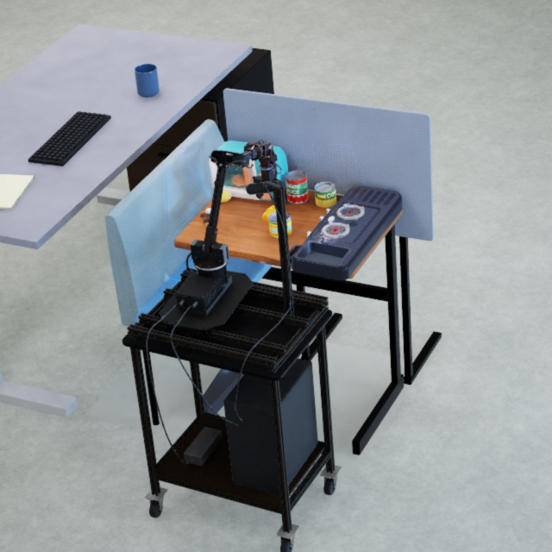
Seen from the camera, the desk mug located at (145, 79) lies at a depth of 5.6 m.
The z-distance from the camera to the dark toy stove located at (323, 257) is 4.7 m.
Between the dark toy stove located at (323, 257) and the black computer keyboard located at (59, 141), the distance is 1.2 m.
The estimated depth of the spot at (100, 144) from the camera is 5.4 m.
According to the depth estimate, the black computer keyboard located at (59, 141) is 5.4 m from the camera.
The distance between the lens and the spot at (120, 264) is 4.8 m.
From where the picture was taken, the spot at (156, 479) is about 4.8 m away.
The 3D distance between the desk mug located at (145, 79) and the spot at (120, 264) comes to 1.0 m.
